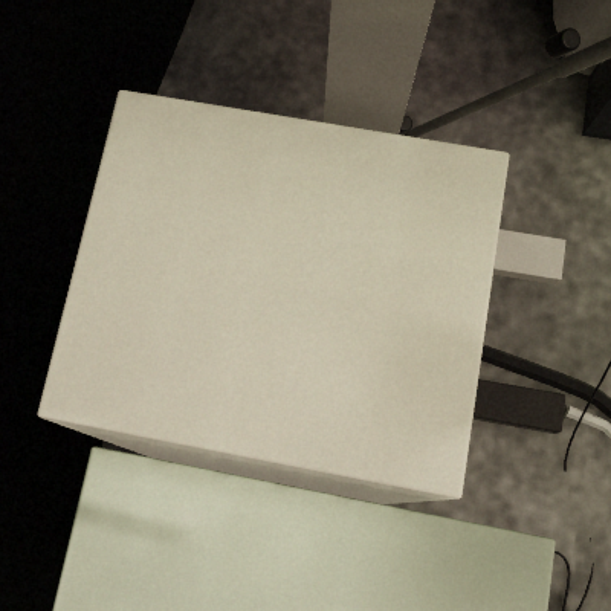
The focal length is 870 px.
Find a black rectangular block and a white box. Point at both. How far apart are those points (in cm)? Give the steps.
Black rectangular block: at (538, 407), depth ≈ 120.6 cm
White box: at (341, 281), depth ≈ 66.4 cm
Offset across the image ≈ 36.0 cm
Depth offset = 120.6 - 66.4 = 54.2 cm
Distance = √(offset across the image² + depth offset²) = √(36.0² + 54.2²) = 65.1 cm
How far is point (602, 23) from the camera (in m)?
1.196
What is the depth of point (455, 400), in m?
0.640
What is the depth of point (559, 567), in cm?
118.4
